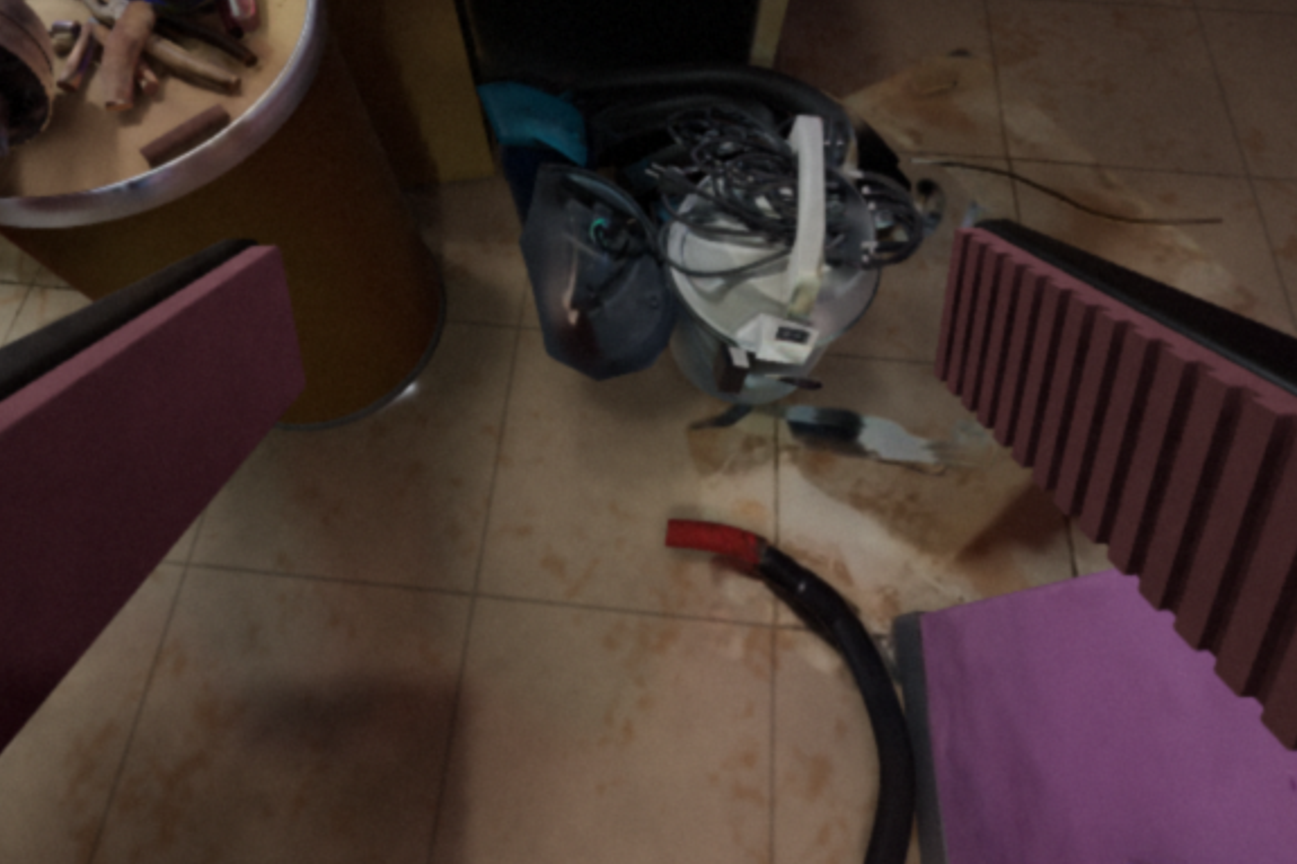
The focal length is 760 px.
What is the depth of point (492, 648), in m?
0.999
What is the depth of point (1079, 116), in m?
1.366
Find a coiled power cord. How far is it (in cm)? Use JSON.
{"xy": [668, 183], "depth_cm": 85.7}
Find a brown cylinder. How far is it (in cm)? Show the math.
Position in the image: (165, 147)
Endpoints: (144, 156), (225, 110)
Apparent size = sqrt((225 - 144)^2 + (156 - 110)^2) = 93 px
Physical size: about 7.3 cm
Depth = focal length * physical size / apparent size = 760 * 7.3 / 93 = 59.7 cm
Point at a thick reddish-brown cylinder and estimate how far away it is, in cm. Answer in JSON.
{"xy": [116, 68], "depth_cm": 63.3}
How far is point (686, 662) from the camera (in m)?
0.989
